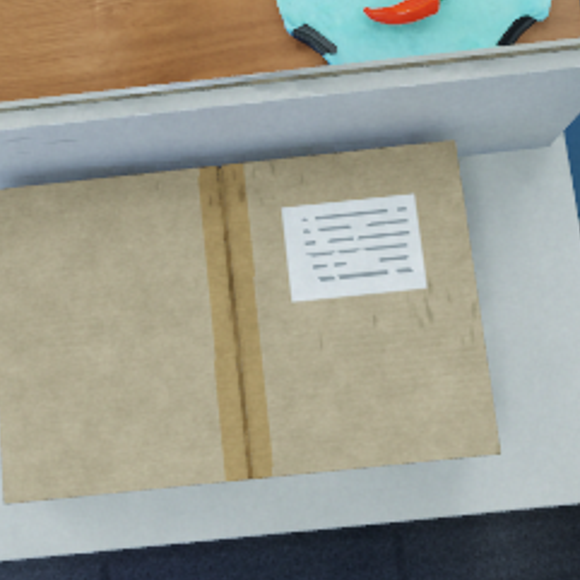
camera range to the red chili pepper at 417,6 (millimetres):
1066
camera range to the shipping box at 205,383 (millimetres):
998
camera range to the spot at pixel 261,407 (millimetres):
996
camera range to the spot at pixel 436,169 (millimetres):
1041
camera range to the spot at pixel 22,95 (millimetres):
1072
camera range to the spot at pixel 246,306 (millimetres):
1012
